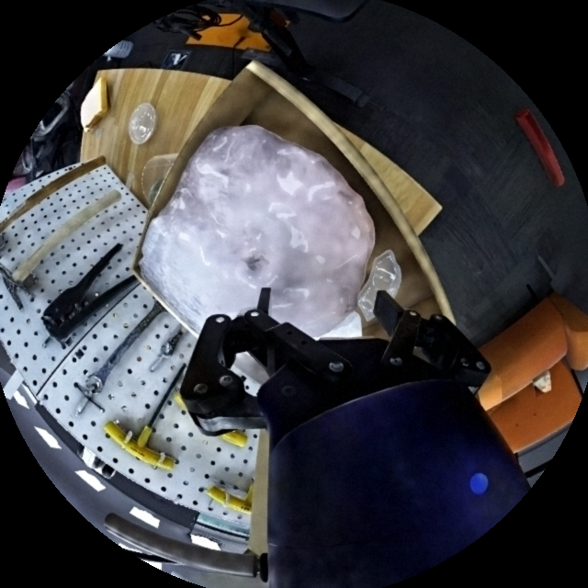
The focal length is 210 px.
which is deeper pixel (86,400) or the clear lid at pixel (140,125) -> the clear lid at pixel (140,125)
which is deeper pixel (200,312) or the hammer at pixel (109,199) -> the hammer at pixel (109,199)
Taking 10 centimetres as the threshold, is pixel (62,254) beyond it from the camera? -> yes
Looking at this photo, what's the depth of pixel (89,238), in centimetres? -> 25.1 centimetres
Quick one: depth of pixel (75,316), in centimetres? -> 17.9 centimetres
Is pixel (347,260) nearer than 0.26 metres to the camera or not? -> yes
